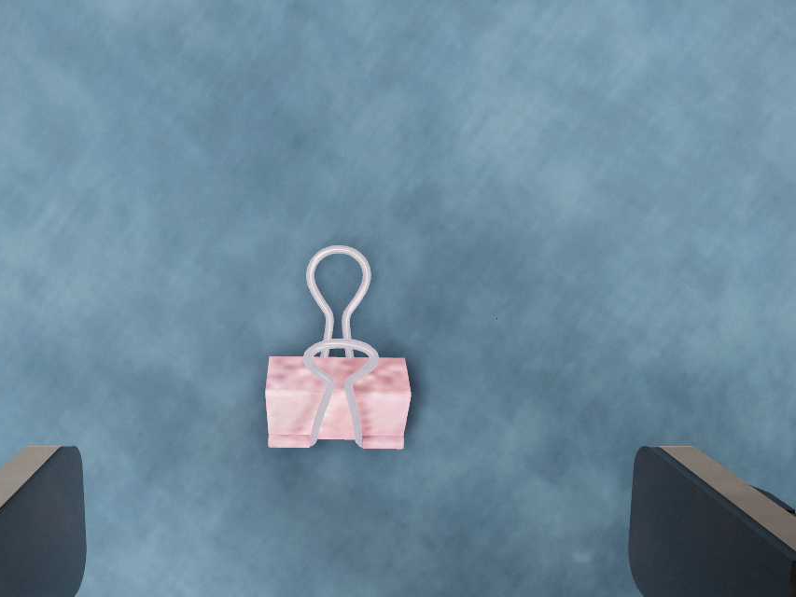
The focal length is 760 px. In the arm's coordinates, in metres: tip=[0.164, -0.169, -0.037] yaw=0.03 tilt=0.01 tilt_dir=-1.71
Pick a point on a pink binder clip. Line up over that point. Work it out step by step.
Pink binder clip: at (343, 403)
Going straight down, the gripper lands at: (345, 405)
Offset right in the picture ≈ 0.000 m
Offset up in the picture ≈ 0.000 m
Picture right, in the arm's axes = (cos(yaw), sin(yaw)) = (cos(0.03), sin(0.03)) = (1.000, 0.030)
Picture up, in the arm's axes = (-sin(yaw), cos(yaw)) = (-0.030, 1.000)
Move = offset right × picture right + offset up × picture up = 0.000 × (1.000, 0.030) + 0.000 × (-0.030, 1.000) = (0.000, 0.000) m
Target = tip + move = (0.164, -0.169) + (0.000, 0.000) = (0.164, -0.169) m
Length of the move = √(0.000² + 0.000²) = 0.000 m
Lined up before moving (within 0.02 m)? 0.000 < 0.02, so yes
